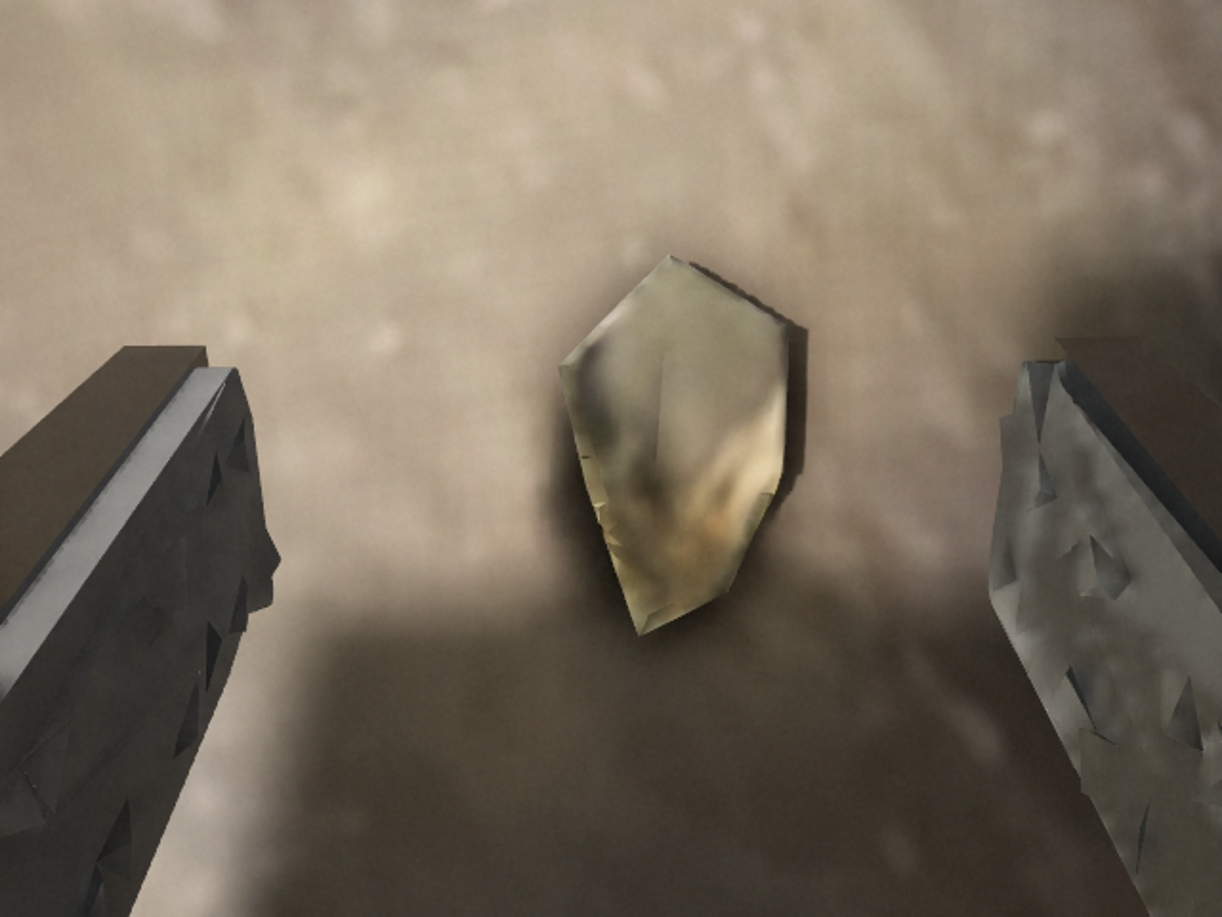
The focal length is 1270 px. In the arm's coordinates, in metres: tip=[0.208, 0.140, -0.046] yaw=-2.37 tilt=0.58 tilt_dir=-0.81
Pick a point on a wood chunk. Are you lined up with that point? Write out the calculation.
Wood chunk: at (638, 425)
Going straight down, the gripper lands at: (625, 524)
Offset right in the image ≈ 0.002 m
Offset up in the image ≈ 0.009 m
Image right, in the arm's axes = (cos(yaw), sin(yaw)) = (cos(-2.37), sin(-2.37)) = (-0.717, -0.697)
Image up, in the arm's axes = (-sin(yaw), cos(yaw)) = (0.697, -0.717)
Move = offset right × image right + offset up × image up = 0.002 × (-0.717, -0.697) + 0.009 × (0.697, -0.717) = (0.005, -0.008) m
Goal = tip + move = (0.208, 0.140) + (0.005, -0.008) = (0.213, 0.132) m
Length of the move = √(0.005² + (-0.008)²) = 0.009 m
Lined up (within 0.02 m)? 0.009 < 0.02, so yes
